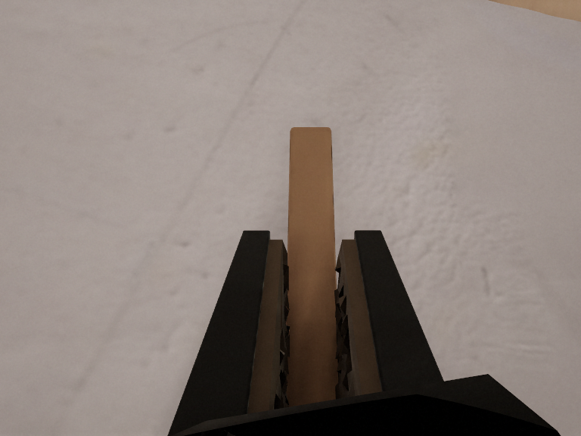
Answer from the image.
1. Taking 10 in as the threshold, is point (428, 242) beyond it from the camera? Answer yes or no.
No
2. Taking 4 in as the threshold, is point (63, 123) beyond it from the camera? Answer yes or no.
Yes
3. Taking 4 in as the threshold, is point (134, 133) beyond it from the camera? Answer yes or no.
Yes
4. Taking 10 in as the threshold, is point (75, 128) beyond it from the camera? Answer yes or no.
No
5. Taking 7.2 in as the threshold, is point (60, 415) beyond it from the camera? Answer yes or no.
No
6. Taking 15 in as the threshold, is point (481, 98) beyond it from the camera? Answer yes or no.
No
